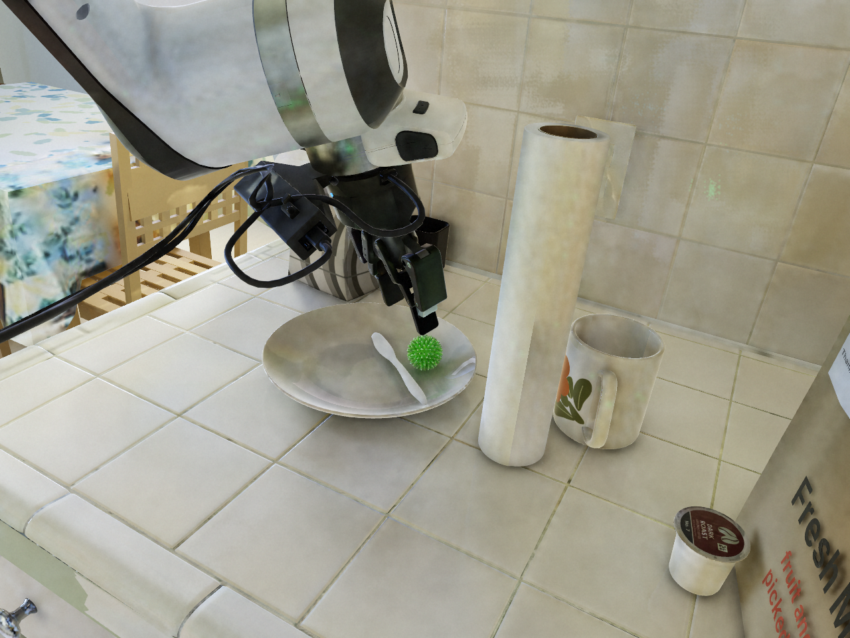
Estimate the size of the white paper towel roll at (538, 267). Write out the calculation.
Physical span ≈ 28.2 cm
Edge pixels: (497, 462), (569, 124)
Apparent span = √((569 − 497)² + (462 − 124)²) = 346 px
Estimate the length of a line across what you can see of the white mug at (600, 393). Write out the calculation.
Physical span ≈ 13.0 cm
Edge pixels: (585, 445), (624, 317)
Apparent span = √((624 − 585)² + (445 − 317)²) = 134 px
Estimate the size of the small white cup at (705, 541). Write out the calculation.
Physical span ≈ 5.9 cm
Edge pixels: (674, 579), (727, 516)
Apparent span = √((727 − 674)² + (579 − 516)²) = 82 px
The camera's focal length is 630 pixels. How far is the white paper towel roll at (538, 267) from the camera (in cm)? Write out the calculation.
Distance = focal length × physical span / apparent span = 630 × 28.2 / 346 = 51.3 cm
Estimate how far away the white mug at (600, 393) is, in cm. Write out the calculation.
Distance = focal length × physical span / apparent span = 630 × 13.0 / 134 = 61.1 cm
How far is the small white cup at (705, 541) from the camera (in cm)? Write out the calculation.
Distance = focal length × physical span / apparent span = 630 × 5.9 / 82 = 45.3 cm
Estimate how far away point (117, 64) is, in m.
0.322
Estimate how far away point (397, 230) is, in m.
0.458
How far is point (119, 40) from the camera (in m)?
0.316
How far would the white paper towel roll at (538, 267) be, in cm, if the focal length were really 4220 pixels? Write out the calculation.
Distance = focal length × physical span / apparent span = 4220 × 28.2 / 346 = 343.9 cm
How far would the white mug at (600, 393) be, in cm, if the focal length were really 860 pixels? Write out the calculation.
Distance = focal length × physical span / apparent span = 860 × 13.0 / 134 = 83.4 cm
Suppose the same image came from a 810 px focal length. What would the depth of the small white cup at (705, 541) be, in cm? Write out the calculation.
Distance = focal length × physical span / apparent span = 810 × 5.9 / 82 = 58.3 cm
